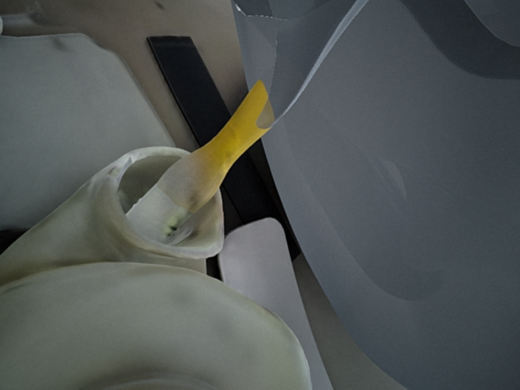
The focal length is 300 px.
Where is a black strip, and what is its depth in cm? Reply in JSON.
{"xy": [199, 103], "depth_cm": 25.0}
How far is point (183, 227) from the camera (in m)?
0.176
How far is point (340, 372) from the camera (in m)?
0.269
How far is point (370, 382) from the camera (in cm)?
29.1
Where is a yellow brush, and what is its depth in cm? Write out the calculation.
Position in the image: (208, 172)
Endpoints: (194, 151), (223, 180)
Size in pixels = √((223 - 194)² + (180 - 151)²) = 41 px
Real size ≈ 2.0 cm
Distance from the camera = focal length · real size / size in pixels = 300 · 2.0 / 41 = 14.6 cm
